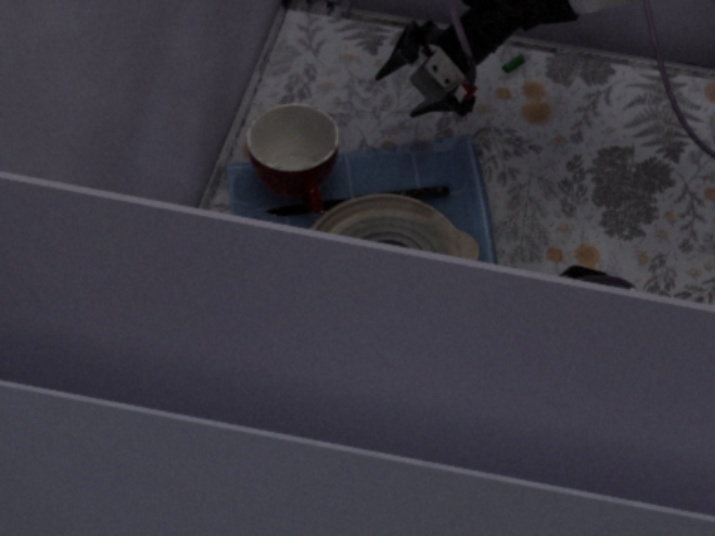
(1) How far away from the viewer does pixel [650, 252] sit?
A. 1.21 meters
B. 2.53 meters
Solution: B
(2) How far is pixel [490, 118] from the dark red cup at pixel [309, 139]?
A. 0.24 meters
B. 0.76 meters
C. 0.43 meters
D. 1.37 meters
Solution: A
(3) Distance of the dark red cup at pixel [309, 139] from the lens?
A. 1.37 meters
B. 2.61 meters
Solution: B
